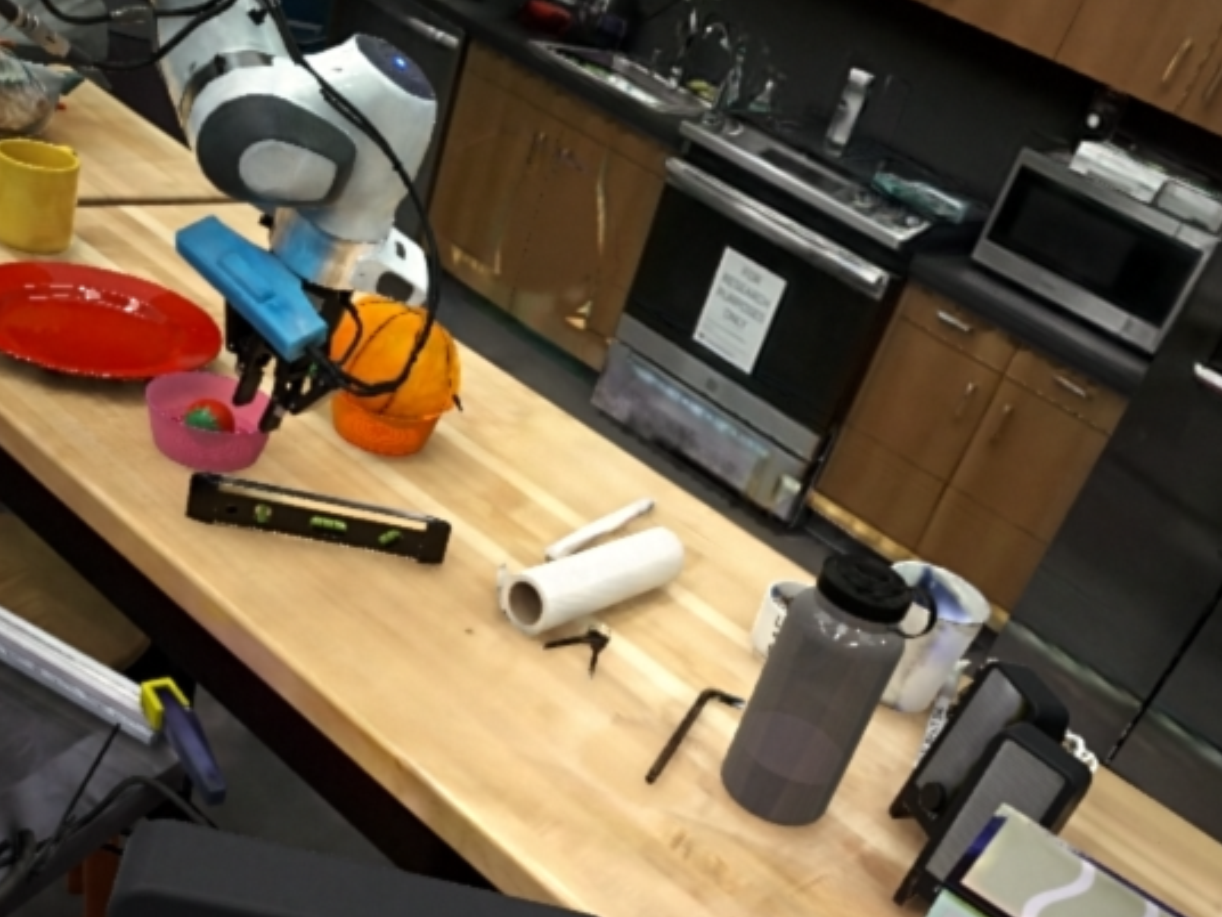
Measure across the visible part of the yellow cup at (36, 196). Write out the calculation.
True size ≈ 13.1 cm
Edges: (36, 141), (36, 254)
Size in pixels = 254 - 141 = 113 px
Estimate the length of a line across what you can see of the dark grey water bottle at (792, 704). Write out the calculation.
True size ≈ 9.1 cm
Edges: (754, 685), (861, 738)
Size in pixels = √((861 - 754)² + (738 - 685)²) = 119 px
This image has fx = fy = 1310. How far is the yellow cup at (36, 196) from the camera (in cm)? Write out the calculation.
Distance = focal length × true size / size in pixels = 1310 × 13.1 / 113 = 151.9 cm
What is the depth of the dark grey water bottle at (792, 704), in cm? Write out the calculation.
Distance = focal length × true size / size in pixels = 1310 × 9.1 / 119 = 100.2 cm
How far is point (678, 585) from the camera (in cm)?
130.0
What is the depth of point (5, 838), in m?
0.867
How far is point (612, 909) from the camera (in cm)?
90.3
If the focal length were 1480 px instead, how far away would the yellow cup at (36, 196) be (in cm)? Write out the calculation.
Distance = focal length × true size / size in pixels = 1480 × 13.1 / 113 = 171.6 cm
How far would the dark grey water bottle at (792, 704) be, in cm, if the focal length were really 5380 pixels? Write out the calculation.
Distance = focal length × true size / size in pixels = 5380 × 9.1 / 119 = 411.4 cm
